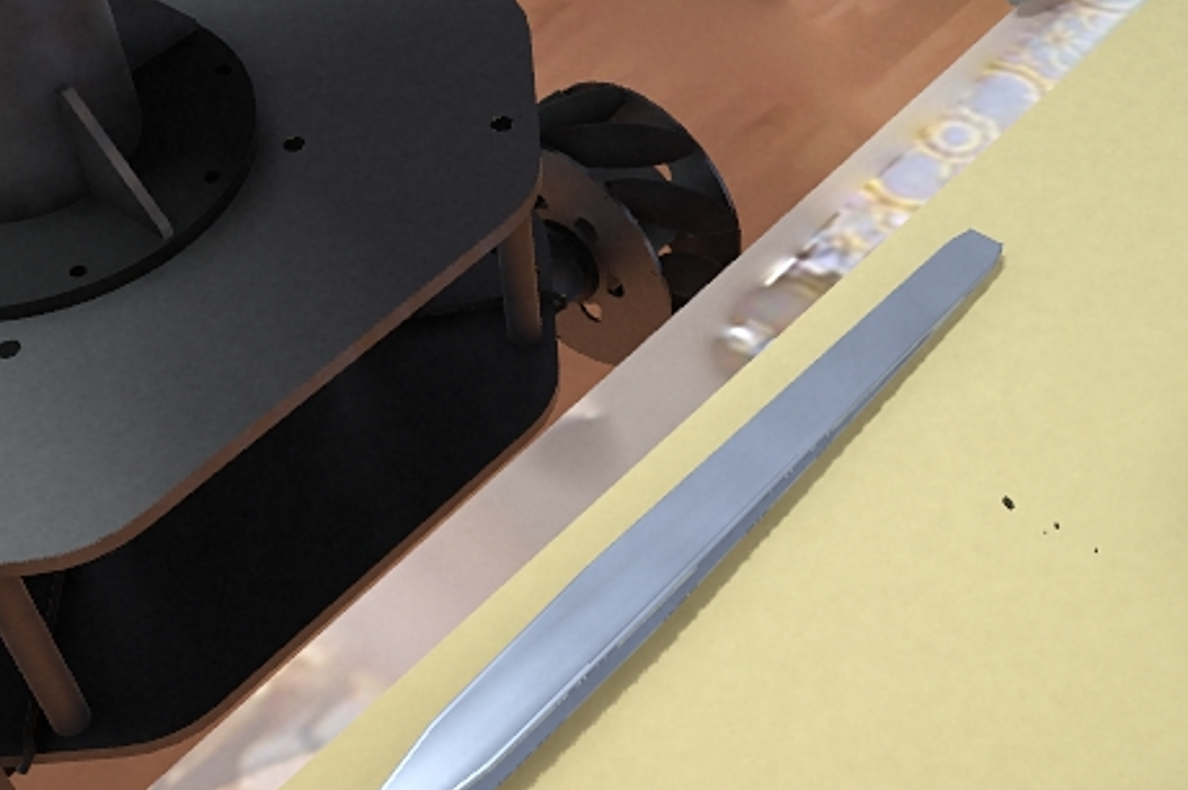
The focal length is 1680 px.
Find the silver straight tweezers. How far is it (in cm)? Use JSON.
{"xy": [858, 370], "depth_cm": 25.1}
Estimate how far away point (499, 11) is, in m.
0.941
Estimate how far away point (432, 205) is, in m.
0.843
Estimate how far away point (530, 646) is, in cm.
22.2
